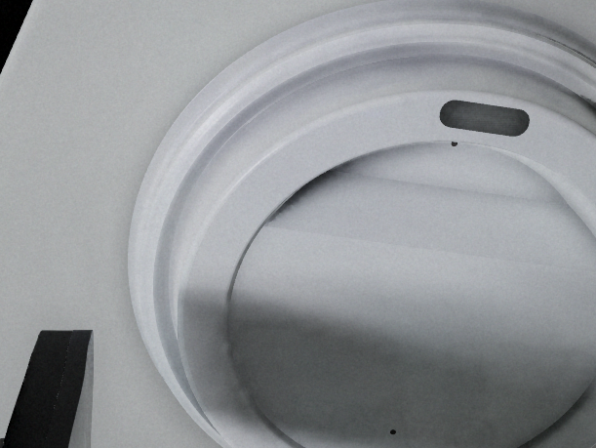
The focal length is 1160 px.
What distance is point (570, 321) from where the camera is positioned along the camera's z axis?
18.1 cm

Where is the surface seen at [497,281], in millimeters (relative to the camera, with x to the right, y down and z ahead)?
(30, 9, 177)

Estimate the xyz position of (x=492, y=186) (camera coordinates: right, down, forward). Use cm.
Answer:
(2.9, -0.6, 17.7)

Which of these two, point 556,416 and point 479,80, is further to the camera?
point 556,416

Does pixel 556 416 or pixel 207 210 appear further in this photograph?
pixel 556 416

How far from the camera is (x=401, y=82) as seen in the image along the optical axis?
0.538ft

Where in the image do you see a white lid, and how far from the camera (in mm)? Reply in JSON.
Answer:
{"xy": [273, 239], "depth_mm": 171}

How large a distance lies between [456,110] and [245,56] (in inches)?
1.35

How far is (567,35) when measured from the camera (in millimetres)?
177

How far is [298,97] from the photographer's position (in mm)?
171

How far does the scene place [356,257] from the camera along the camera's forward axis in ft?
0.57

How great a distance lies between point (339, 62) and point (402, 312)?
0.129 feet

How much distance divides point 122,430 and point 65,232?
0.04 metres

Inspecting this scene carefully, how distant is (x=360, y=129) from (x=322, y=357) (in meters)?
0.04

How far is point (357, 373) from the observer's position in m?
0.18

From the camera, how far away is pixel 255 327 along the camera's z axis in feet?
0.58

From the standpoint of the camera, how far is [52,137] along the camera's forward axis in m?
0.18
